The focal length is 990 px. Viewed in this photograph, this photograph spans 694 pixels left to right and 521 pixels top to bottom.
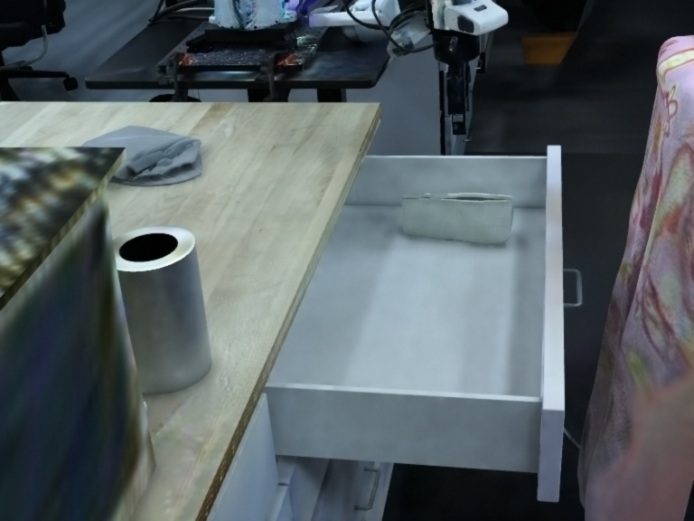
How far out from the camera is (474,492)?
216.7 centimetres

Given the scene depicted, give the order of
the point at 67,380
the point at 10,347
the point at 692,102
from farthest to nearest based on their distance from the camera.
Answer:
the point at 692,102 → the point at 67,380 → the point at 10,347

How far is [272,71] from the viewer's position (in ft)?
6.189

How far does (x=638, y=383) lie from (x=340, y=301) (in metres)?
0.465

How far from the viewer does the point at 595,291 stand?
9.352ft

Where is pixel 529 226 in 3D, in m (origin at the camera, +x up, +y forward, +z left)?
(0.059, 1.727, -0.319)

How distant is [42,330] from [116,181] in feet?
2.935

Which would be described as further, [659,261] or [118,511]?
[659,261]

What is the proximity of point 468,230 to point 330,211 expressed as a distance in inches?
12.90

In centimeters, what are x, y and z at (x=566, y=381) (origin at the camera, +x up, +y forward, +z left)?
(-30.4, 249.3, -55.2)

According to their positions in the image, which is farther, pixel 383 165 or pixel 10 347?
pixel 383 165

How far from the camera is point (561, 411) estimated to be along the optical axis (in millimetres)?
1100

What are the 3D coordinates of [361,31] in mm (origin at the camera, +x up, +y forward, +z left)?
(464, 2006, -30)

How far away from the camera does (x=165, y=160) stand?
160.7 centimetres

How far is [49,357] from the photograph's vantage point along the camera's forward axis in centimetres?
73.8

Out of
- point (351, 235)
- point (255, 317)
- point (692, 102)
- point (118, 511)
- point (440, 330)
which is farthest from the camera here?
point (351, 235)

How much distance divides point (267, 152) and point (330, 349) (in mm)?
398

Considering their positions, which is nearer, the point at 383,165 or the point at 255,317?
the point at 255,317

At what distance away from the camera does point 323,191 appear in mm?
1512

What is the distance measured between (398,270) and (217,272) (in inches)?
15.94

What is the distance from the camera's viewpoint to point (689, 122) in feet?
4.314

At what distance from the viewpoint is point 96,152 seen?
820 millimetres

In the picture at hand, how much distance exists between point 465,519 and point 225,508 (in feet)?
3.859
